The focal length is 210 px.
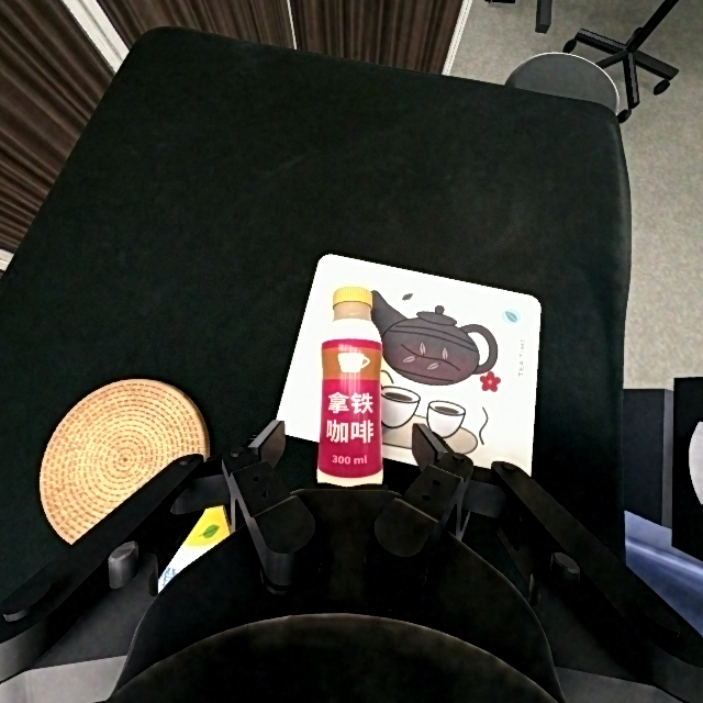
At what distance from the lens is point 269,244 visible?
0.26 meters

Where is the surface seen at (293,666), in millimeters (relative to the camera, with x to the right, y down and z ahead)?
(-5, 28, 19)

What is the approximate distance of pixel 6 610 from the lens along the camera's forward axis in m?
0.04

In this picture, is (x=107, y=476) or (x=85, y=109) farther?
(x=85, y=109)

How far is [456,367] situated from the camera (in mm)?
227

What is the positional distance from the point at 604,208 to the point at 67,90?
3.161 ft

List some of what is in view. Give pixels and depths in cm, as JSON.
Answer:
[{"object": "magenta latte bottle", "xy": [341, 379], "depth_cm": 17.0}]

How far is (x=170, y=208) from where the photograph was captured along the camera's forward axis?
264 mm

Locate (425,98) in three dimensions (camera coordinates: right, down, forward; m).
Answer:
(0.106, -0.363, 0.299)

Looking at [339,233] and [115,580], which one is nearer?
[115,580]

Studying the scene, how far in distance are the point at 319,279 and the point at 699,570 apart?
0.62m

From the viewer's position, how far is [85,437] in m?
0.20

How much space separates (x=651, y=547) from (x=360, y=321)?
1.778ft

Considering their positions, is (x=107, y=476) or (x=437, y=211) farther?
(x=437, y=211)

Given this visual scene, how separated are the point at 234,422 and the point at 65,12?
2.516 ft

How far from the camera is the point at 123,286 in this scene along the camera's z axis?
24.5 cm

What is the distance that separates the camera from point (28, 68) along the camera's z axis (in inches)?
14.87

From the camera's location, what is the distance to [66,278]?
0.807ft
